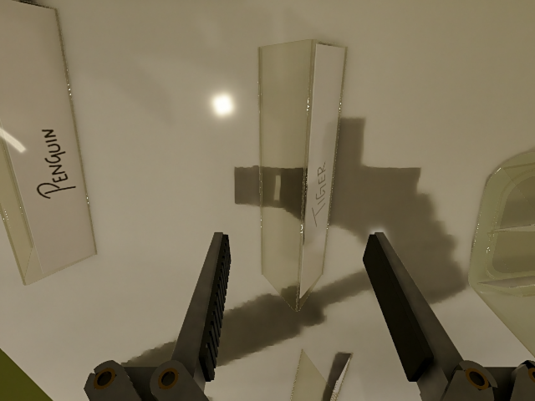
I need to move sideways to line up with pixel (71, 399), and the move is 11.0 inches left.
I need to move sideways to line up with pixel (119, 45), and the move is 4.7 inches left.
I need to move sideways to line up with pixel (265, 318), and the move is 0.7 inches left.
For the fingertips to be even with the tiger name plate stand at (305, 122), the arm must advance 1.6 inches.
